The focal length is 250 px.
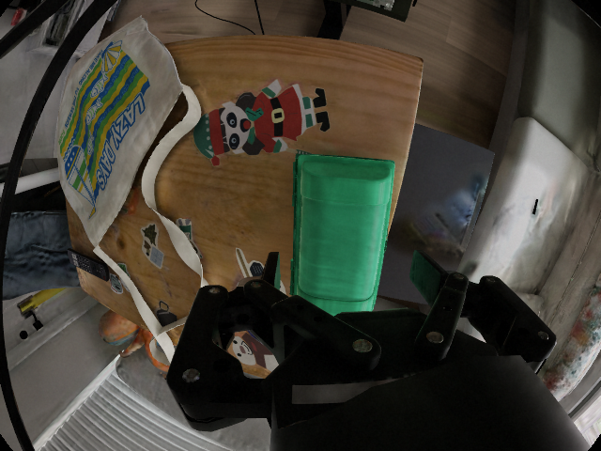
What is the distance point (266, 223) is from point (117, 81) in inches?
12.61

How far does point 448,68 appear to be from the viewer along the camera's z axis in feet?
3.020

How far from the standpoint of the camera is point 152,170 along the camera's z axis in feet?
0.936

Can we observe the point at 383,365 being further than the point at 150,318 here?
No

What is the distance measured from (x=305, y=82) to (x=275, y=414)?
271 mm

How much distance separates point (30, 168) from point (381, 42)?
147.4 cm

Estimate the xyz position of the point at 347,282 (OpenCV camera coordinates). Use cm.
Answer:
(3.6, 4.3, 18.4)

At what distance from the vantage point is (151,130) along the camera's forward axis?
259 mm

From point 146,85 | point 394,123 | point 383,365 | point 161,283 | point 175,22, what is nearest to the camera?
point 383,365

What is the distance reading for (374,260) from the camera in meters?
0.182

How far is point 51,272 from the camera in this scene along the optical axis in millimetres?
445

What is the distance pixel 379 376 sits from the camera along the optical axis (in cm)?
6.0

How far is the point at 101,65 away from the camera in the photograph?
257 mm

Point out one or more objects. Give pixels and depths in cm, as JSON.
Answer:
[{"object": "green box", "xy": [332, 224], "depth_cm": 17.3}, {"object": "cream tote bag", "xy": [119, 67], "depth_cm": 25.6}, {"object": "remote control", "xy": [103, 273], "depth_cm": 36.4}]

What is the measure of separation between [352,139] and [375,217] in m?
0.112

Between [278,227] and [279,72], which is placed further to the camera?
[278,227]

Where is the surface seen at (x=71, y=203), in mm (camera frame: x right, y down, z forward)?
(-435, -42, 338)

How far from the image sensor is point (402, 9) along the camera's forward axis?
340 mm
